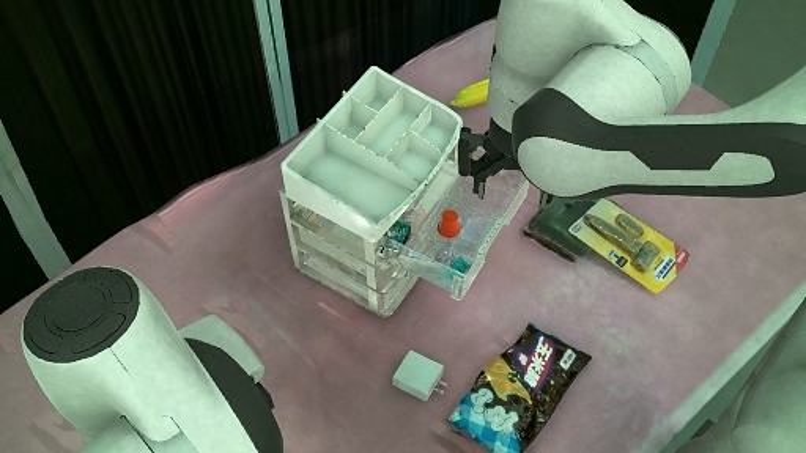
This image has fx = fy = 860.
Query: closer to camera: the yellow banana or the white charger plug?
Result: white charger plug
